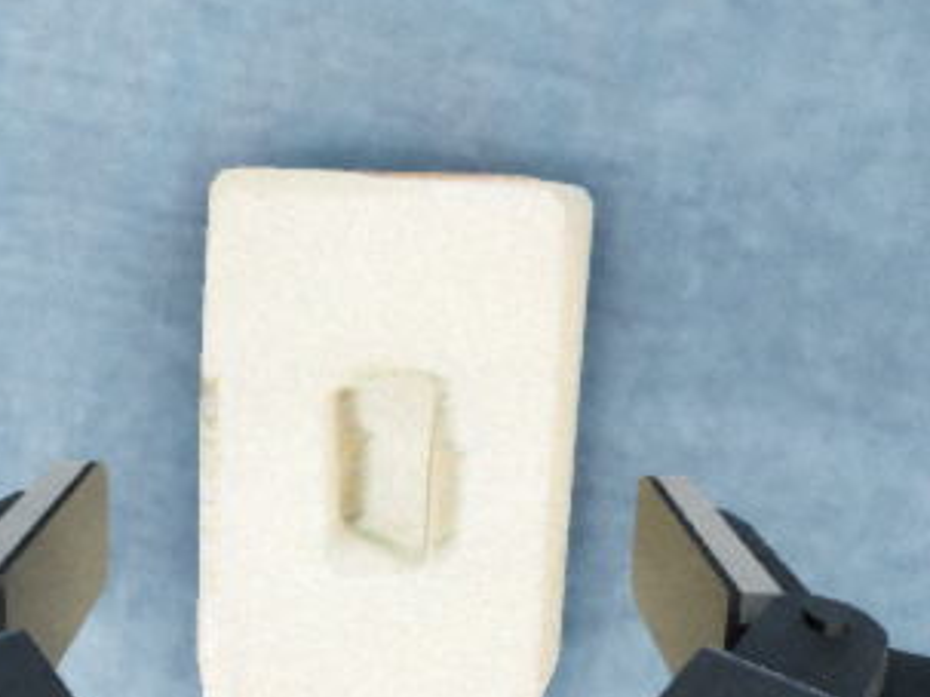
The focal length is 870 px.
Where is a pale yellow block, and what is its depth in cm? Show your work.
Pixel: (418, 403)
Edges: (200, 444), (573, 460)
Size in pixels = sqrt((573 - 200)**2 + (460 - 444)**2) = 373 px
True size ~ 7.3 cm
Depth = focal length * true size / size in pixels = 870 * 7.3 / 373 = 17.0 cm
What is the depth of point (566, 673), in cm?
19.9
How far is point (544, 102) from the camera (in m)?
0.180
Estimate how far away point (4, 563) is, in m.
0.104
